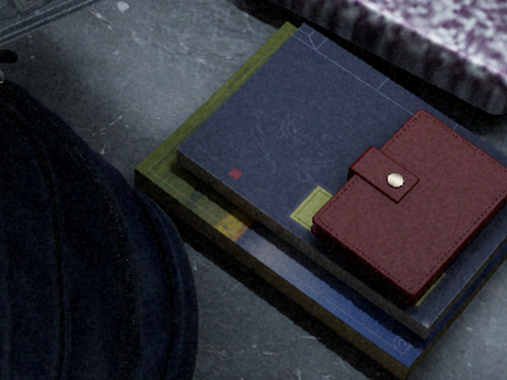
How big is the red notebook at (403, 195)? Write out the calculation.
True size ≈ 8.1 cm
Endpoints: (356, 160), (469, 245)
Size in the image = √((469 − 356)² + (245 − 160)²) = 141 px
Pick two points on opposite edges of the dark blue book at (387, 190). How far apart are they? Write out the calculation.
True size ≈ 18.3 cm
Endpoints: (240, 86), (489, 263)
Size in the image = √((489 − 240)² + (263 − 86)²) = 305 px
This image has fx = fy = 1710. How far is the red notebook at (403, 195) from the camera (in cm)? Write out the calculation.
Distance = focal length × true size / size in the image = 1710 × 8.1 / 141 = 98.2 cm
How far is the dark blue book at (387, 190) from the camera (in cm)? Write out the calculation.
Distance = focal length × true size / size in the image = 1710 × 18.3 / 305 = 102.6 cm
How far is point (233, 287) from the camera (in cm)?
99.2
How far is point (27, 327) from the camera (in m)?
0.907
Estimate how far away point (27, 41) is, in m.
1.093
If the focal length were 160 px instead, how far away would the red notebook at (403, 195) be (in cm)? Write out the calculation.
Distance = focal length × true size / size in the image = 160 × 8.1 / 141 = 9.2 cm
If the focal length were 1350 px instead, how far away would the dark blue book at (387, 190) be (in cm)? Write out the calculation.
Distance = focal length × true size / size in the image = 1350 × 18.3 / 305 = 81.0 cm
